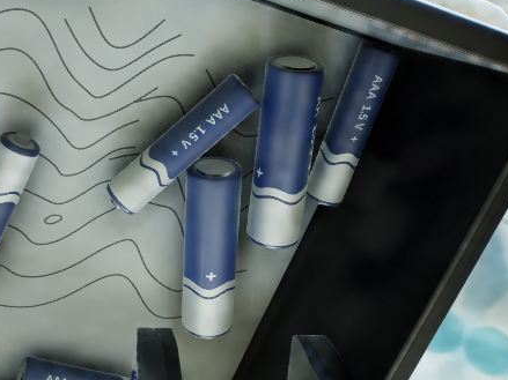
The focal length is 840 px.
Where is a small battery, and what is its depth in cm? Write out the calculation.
Pixel: (336, 180)
Endpoints: (319, 204), (383, 43)
Size in pixels = √((383 − 319)² + (204 − 43)²) = 173 px
Physical size ≈ 4.4 cm
Depth = focal length × physical size / size in pixels = 840 × 4.4 / 173 = 21.4 cm
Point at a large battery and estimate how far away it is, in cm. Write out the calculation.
Pixel: (219, 270)
Endpoints: (208, 338), (214, 157)
Size in pixels = √((214 − 208)² + (338 − 157)²) = 181 px
Physical size ≈ 5.0 cm
Depth = focal length × physical size / size in pixels = 840 × 5.0 / 181 = 23.2 cm
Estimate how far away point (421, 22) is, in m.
0.16
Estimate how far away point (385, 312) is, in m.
0.20
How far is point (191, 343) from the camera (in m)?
0.24
